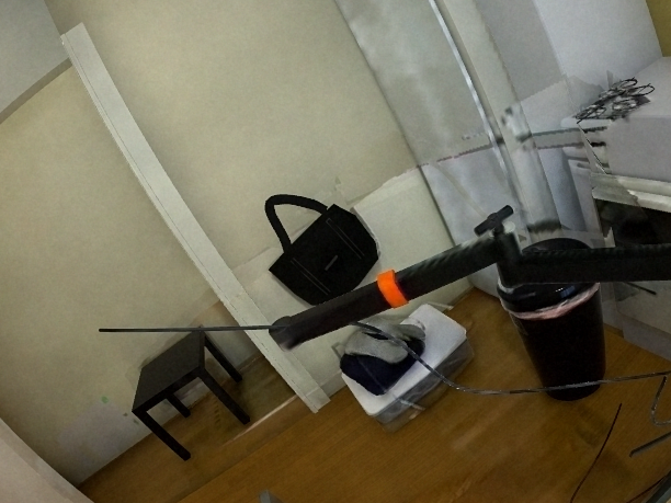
Input: What's the z-distance of the storage box @ x=393, y=416 from the camera (mm)? Reply in plain English.
Output: About 1654 millimeters.
Input: What's the z-distance of point x=636, y=444 from the camera (mm)? Reply in plain English.
Output: About 1003 millimeters.
Input: What's the z-distance of point x=572, y=412 from the camera (mm)? Reply in plain English.
Output: About 1264 millimeters.
Input: What's the z-distance of point x=417, y=278 from the camera (mm)? Reply in plain English.
Output: About 353 millimeters.
Input: What's the z-distance of point x=659, y=498 from the camera (mm)? Reply in plain English.
Output: About 292 millimeters.
Input: What's the z-distance of point x=582, y=135 from the camera (mm)? Reply in plain English.
Output: About 1044 millimeters.
